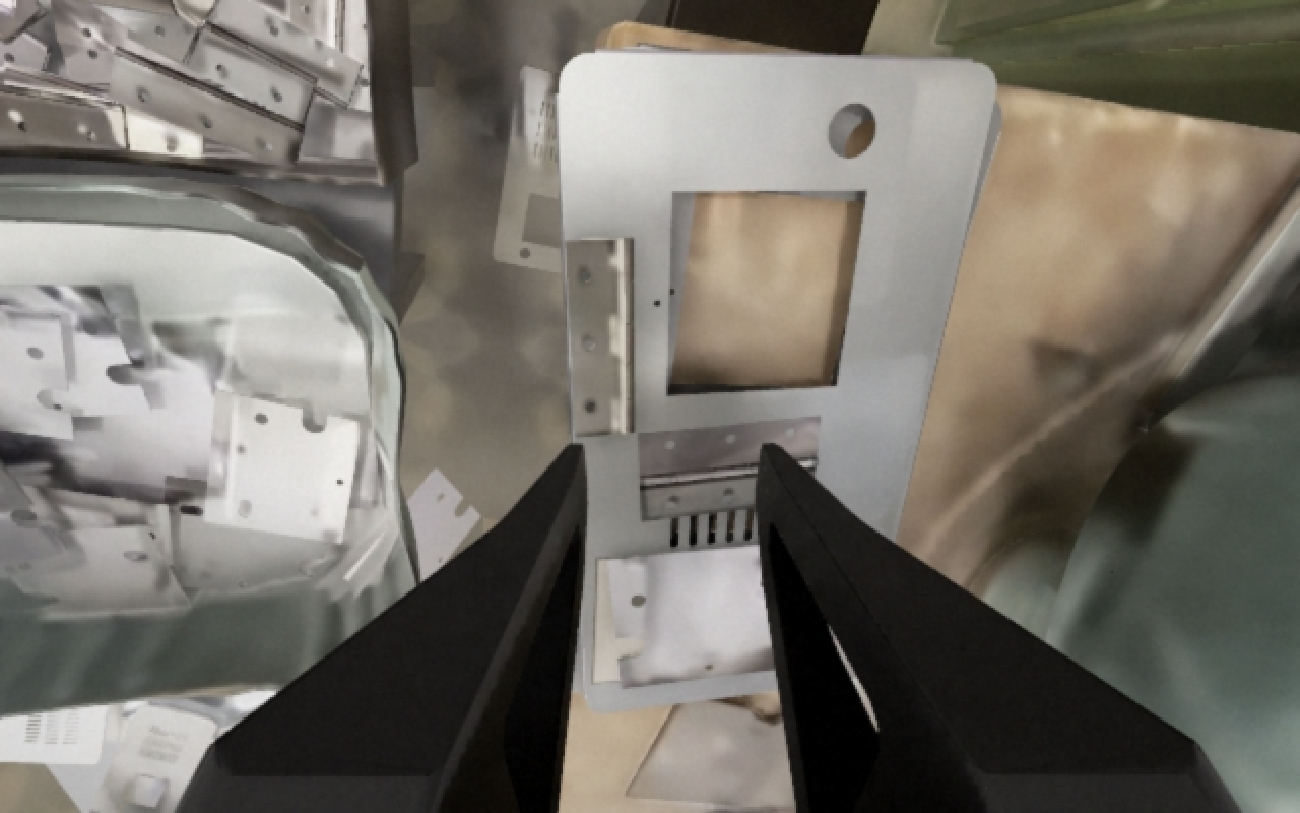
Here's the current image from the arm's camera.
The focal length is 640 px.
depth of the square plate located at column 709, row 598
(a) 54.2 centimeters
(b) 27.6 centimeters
b
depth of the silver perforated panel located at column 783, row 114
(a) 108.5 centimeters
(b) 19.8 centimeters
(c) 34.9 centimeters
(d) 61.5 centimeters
b
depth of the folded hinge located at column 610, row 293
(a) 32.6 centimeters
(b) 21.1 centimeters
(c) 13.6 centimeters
b
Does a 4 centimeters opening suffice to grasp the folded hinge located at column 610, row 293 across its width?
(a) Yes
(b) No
a
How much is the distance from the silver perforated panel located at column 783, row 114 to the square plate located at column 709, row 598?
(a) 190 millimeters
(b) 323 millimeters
a
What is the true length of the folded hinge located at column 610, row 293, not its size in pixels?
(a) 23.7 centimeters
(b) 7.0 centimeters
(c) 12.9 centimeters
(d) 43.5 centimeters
b
